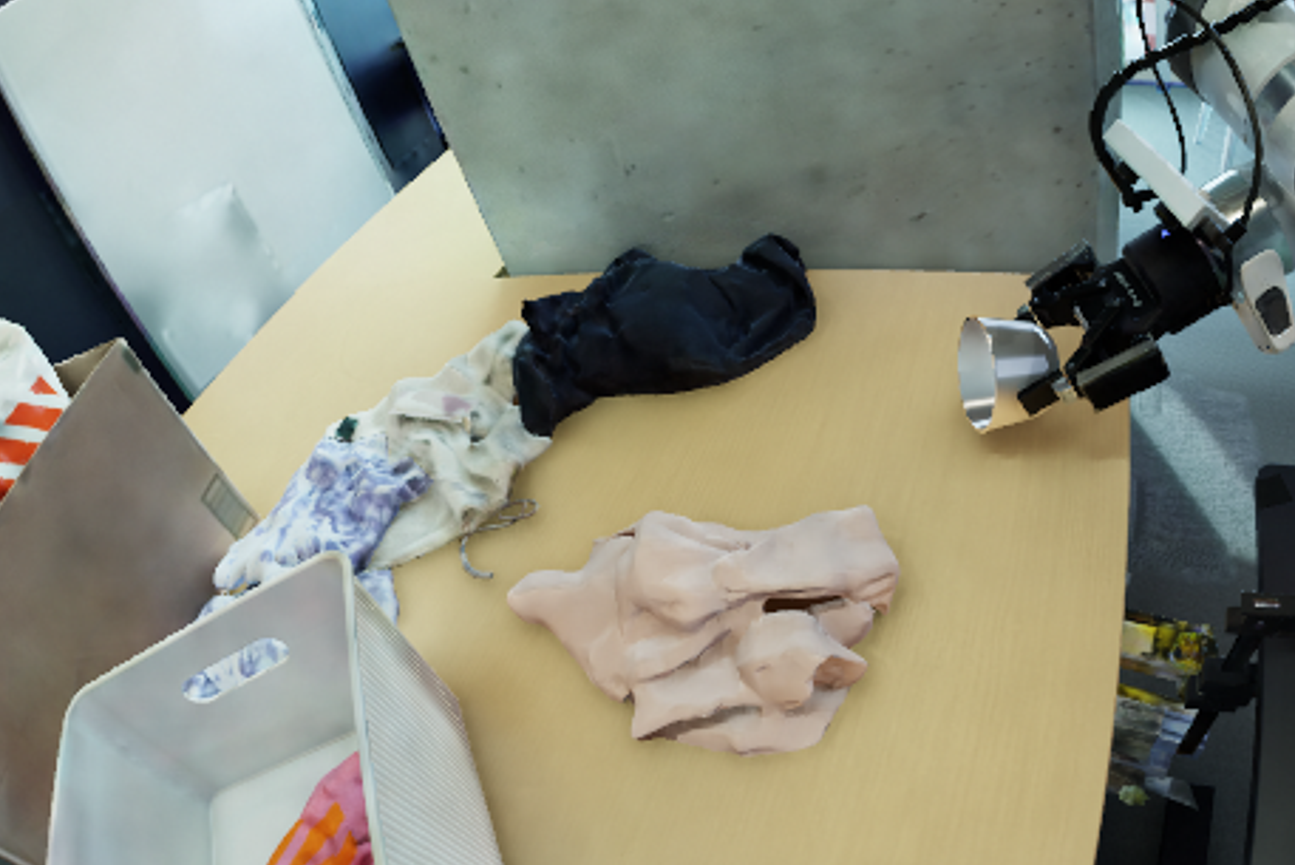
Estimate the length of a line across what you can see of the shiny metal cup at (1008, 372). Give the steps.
Actual size ≈ 7.6 cm
Edges: (1008, 320), (1008, 425)
Size in pixels = 425 - 320 = 105 px
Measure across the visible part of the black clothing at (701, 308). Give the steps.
Actual size ≈ 29.4 cm
Edges: (510, 366), (807, 277)
Size in pixels = √((807 - 510)² + (366 - 277)²) = 310 px
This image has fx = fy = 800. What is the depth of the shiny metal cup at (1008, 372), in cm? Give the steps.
Depth = focal length · actual size / size in pixels = 800 · 7.6 / 105 = 57.9 cm
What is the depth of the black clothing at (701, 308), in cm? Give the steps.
Depth = focal length · actual size / size in pixels = 800 · 29.4 / 310 = 75.9 cm
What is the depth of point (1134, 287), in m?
0.518
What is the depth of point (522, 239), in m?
0.951
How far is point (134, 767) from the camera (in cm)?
44.3
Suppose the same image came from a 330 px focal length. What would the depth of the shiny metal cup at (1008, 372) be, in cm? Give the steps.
Depth = focal length · actual size / size in pixels = 330 · 7.6 / 105 = 23.9 cm
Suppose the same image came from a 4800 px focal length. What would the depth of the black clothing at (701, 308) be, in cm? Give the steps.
Depth = focal length · actual size / size in pixels = 4800 · 29.4 / 310 = 455.2 cm
